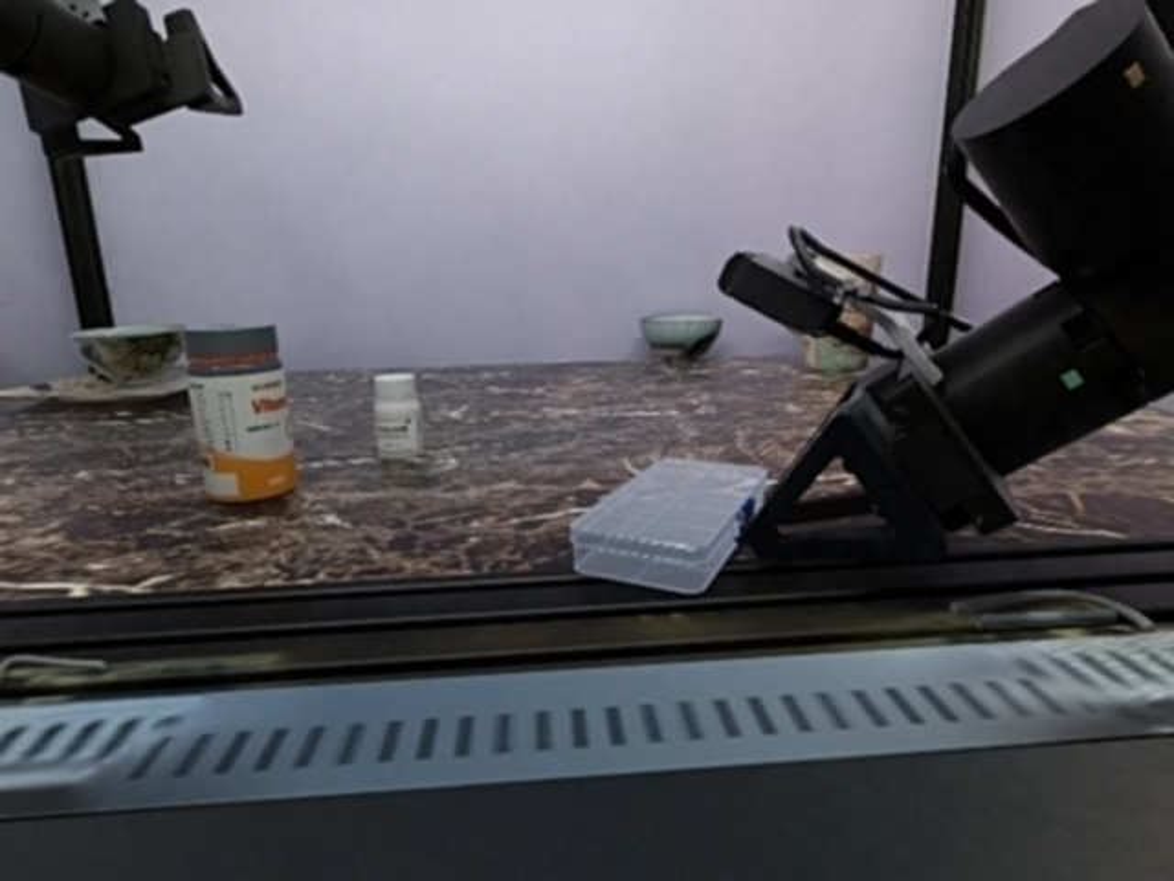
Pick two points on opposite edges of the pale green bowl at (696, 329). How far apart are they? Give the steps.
Actual size ~ 9.9 cm
Opposite edges: (644, 339), (717, 339)
Apparent size = 717 - 644 = 73 px
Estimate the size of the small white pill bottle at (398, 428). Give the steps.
Actual size ~ 4.5 cm
Opposite edges: (396, 396), (401, 458)
Apparent size = sqrt((401 - 396)**2 + (458 - 396)**2) = 62 px
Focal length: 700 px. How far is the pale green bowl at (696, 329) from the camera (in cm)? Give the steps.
Distance from the camera = focal length * actual size / apparent size = 700 * 9.9 / 73 = 94.9 cm
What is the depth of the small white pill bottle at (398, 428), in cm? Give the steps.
Distance from the camera = focal length * actual size / apparent size = 700 * 4.5 / 62 = 50.8 cm
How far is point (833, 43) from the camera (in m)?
0.971
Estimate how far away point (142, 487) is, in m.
0.463
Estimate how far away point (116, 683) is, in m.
0.248
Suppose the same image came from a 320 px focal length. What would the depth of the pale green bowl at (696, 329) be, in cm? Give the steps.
Distance from the camera = focal length * actual size / apparent size = 320 * 9.9 / 73 = 43.4 cm
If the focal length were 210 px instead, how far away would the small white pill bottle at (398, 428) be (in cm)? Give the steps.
Distance from the camera = focal length * actual size / apparent size = 210 * 4.5 / 62 = 15.2 cm
